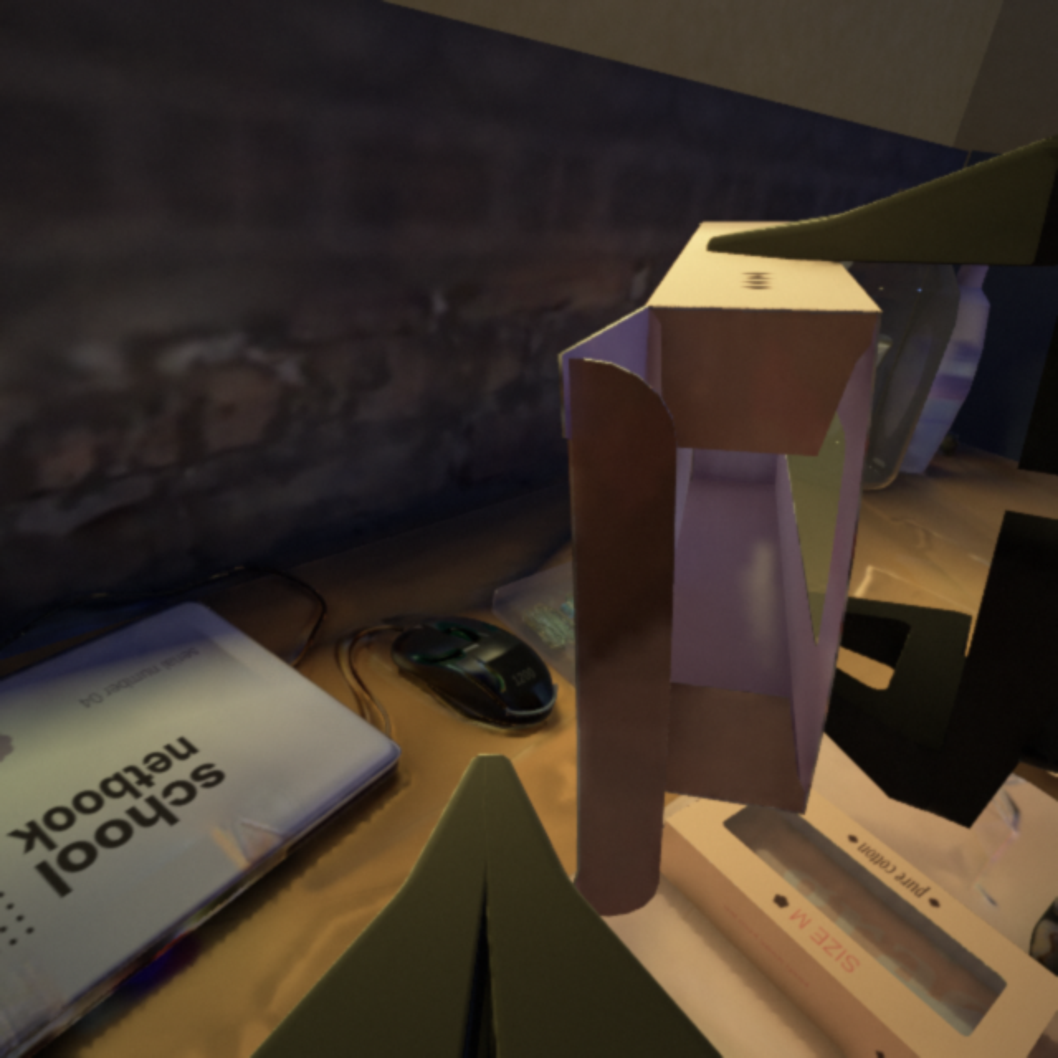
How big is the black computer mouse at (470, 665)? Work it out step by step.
True span ≈ 11.8 cm
Endpoints: (403, 632), (553, 707)
Apparent span = √((553 - 403)² + (707 - 632)²) = 168 px
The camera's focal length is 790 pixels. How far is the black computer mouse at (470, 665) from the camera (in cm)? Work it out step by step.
Distance from the camera = focal length × true span / apparent span = 790 × 11.8 / 168 = 55.5 cm
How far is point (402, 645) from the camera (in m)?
0.547
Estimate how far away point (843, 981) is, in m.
0.357
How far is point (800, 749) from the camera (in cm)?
16.5
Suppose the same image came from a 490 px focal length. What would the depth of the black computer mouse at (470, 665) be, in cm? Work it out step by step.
Distance from the camera = focal length × true span / apparent span = 490 × 11.8 / 168 = 34.4 cm
